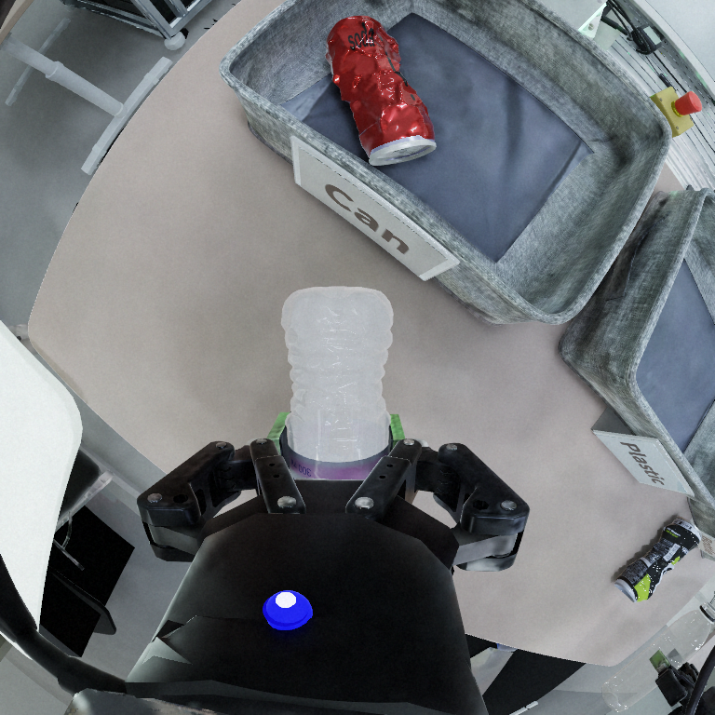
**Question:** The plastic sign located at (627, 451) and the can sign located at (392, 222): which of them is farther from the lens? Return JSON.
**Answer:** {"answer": "plastic sign"}

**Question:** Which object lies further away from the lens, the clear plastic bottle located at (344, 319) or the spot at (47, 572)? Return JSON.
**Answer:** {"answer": "spot at (47, 572)"}

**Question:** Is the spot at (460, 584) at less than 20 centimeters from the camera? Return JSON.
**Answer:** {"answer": false}

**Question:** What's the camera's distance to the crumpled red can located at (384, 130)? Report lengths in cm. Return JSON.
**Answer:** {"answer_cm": 20.2}

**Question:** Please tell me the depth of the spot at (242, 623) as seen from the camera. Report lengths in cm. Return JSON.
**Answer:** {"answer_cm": 4.4}

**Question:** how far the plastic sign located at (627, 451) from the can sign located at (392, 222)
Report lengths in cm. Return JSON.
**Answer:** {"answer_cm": 30.3}

